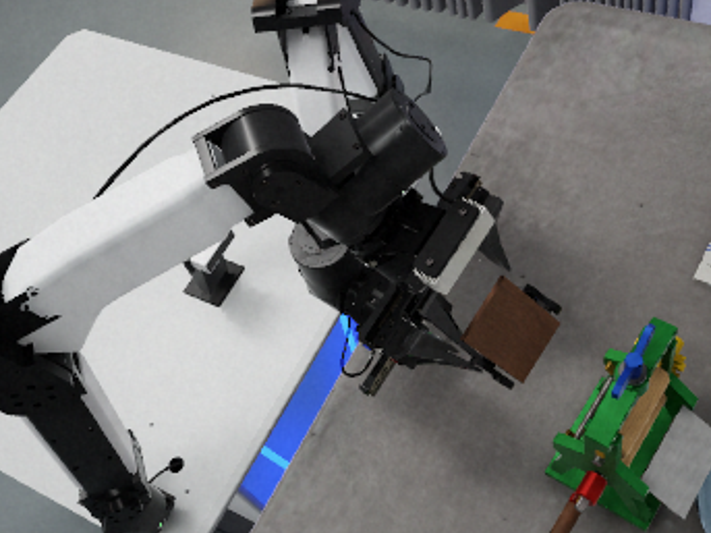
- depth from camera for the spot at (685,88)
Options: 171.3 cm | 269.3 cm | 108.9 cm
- 108.9 cm
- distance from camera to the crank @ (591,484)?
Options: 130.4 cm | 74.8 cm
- 74.8 cm
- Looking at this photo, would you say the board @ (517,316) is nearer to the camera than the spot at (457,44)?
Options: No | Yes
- Yes
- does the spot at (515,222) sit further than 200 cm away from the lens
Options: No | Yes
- No
